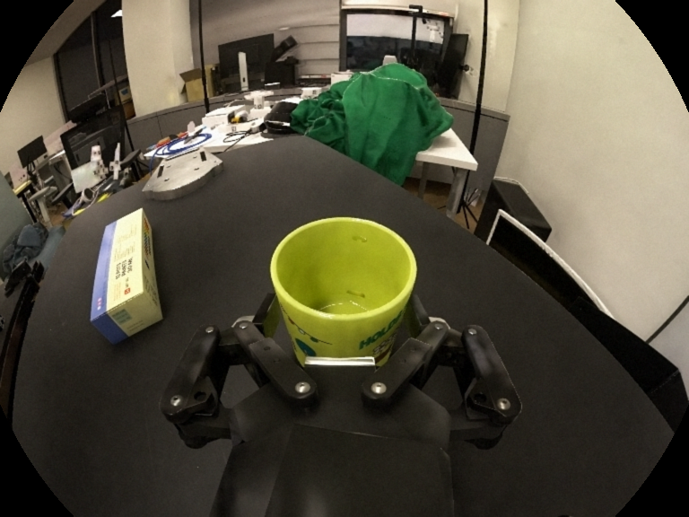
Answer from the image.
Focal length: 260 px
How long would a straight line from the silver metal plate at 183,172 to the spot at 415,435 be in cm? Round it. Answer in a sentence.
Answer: Taking depth into account, the silver metal plate at 183,172 and the spot at 415,435 are 58 cm apart.
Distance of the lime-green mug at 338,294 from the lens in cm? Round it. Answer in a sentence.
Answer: The lime-green mug at 338,294 appears at a camera distance of 23 cm.
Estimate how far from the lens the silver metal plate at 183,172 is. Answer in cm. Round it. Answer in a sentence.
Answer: The z-distance from the camera to the silver metal plate at 183,172 is 45 cm.
